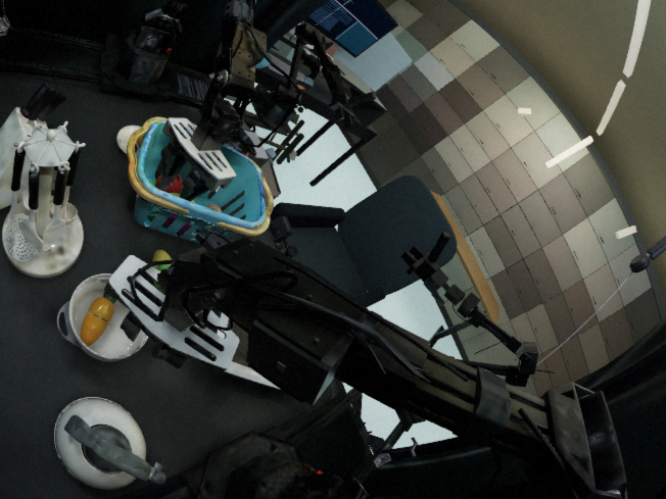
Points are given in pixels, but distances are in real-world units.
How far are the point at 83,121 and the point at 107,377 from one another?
0.493 metres

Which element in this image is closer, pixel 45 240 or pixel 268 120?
pixel 45 240

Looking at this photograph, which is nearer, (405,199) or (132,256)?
(132,256)

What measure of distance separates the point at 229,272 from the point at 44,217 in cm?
33.6

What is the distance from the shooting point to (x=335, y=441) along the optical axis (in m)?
0.532

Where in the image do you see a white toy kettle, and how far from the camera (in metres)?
[90, 411], 0.219 metres

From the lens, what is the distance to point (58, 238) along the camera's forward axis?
29.4 cm

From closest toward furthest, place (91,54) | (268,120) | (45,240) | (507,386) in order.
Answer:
1. (507,386)
2. (45,240)
3. (91,54)
4. (268,120)

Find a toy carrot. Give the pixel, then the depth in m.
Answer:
[107, 312], 0.310 m

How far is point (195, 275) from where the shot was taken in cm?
17.0

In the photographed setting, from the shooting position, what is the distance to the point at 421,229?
50.18 inches

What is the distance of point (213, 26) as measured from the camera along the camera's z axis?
26.09 inches

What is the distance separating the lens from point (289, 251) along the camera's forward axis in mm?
683

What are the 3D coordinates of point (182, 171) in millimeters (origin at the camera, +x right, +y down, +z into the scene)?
(-294, -151, 517)

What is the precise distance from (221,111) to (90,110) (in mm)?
392

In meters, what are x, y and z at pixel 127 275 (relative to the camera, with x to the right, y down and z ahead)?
(-0.196, 0.027, 0.237)

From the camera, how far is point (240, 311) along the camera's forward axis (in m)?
0.179

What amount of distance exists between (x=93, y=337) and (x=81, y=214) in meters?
0.212

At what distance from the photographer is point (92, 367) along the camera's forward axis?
28.4cm

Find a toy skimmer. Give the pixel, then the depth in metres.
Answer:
(19, 161), 0.172 metres
